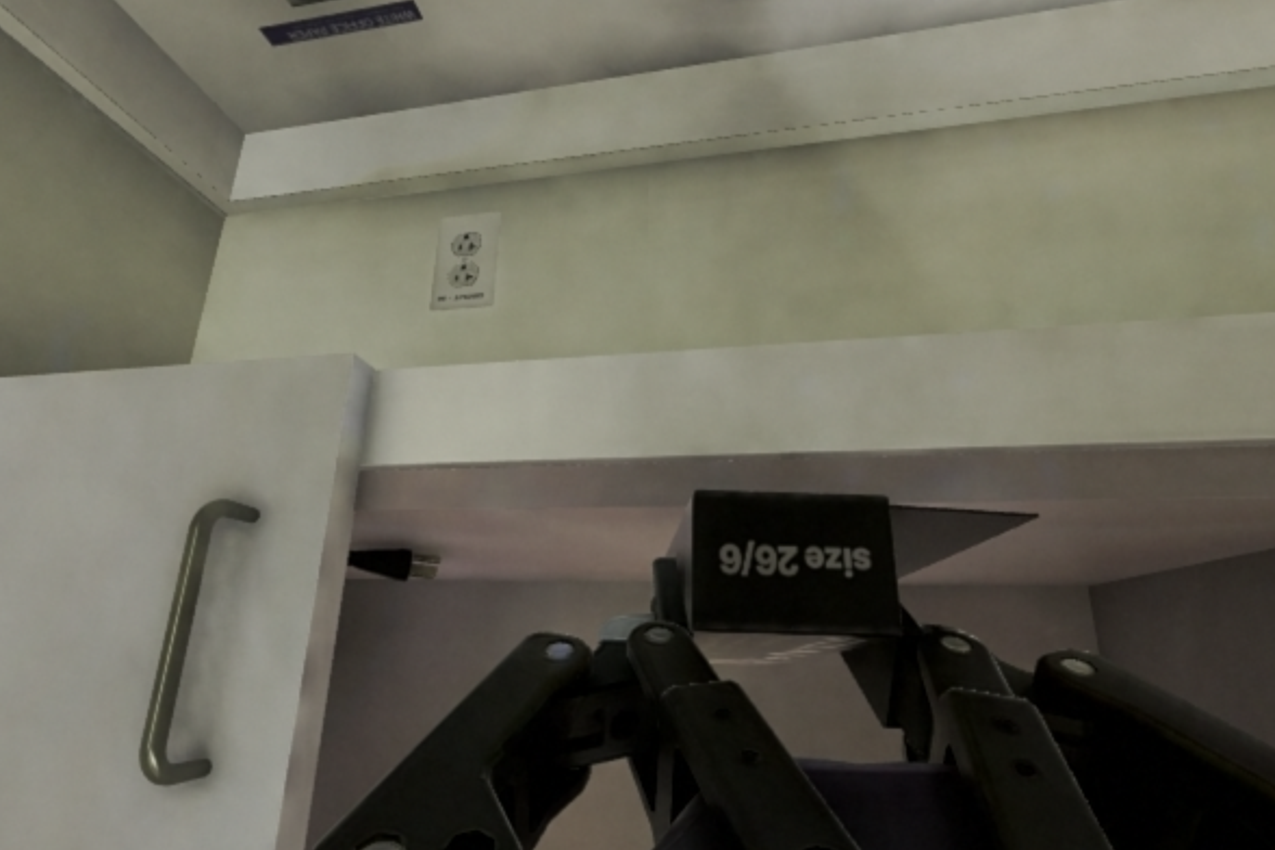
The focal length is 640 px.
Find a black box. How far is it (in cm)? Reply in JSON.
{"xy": [783, 558], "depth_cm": 12.9}
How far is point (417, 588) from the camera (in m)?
0.594
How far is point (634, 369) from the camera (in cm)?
28.3
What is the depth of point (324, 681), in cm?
26.9
